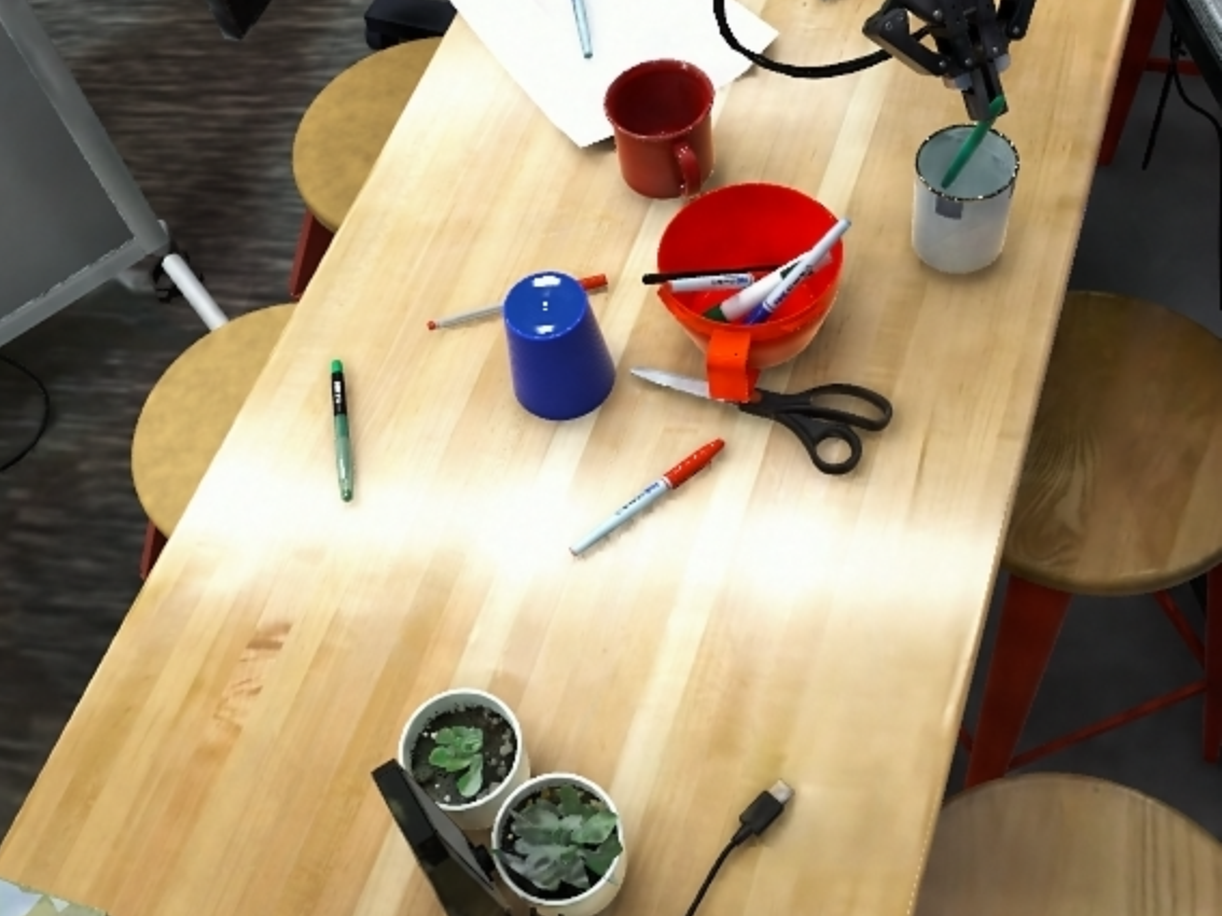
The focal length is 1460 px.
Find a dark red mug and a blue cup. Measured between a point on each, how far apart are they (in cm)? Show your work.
Dark red mug: pixel (677, 104), depth: about 122.9 cm
Blue cup: pixel (544, 309), depth: about 106.5 cm
Difference across the image: about 21.7 cm
Depth difference = 122.9 - 106.5 = 16.4 cm
Total distance = sqrt(difference across the image^2 + depth difference^2) = sqrt(21.7^2 + 16.4^2) = 27.2 cm
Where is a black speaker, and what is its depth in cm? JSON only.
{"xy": [417, 817], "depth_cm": 79.4}
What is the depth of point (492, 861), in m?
0.903
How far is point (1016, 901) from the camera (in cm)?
118.1
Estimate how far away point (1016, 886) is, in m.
1.187
